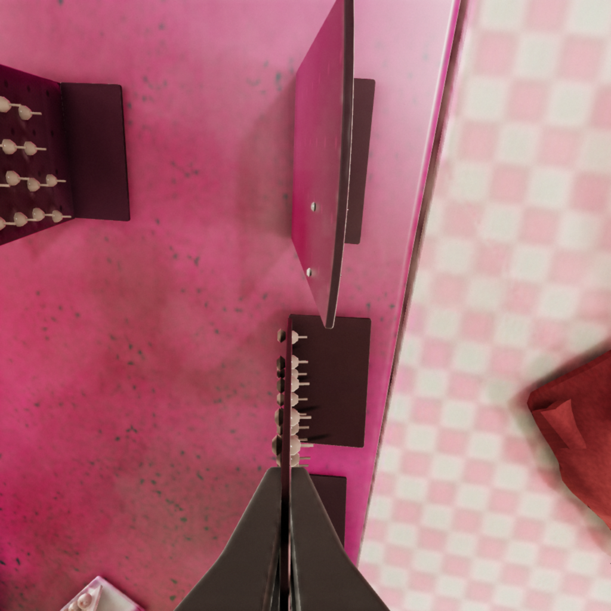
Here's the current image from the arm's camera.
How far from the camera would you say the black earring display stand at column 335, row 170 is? around 3.4 in
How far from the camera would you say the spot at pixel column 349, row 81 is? around 3.0 in
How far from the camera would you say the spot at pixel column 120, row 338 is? around 8.5 in
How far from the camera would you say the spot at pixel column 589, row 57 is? around 6.3 in
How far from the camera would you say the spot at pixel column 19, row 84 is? around 6.0 in
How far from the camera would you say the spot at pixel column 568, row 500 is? around 8.5 in
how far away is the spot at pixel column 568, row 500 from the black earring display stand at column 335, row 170 around 8.4 in
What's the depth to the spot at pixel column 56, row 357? around 8.8 in
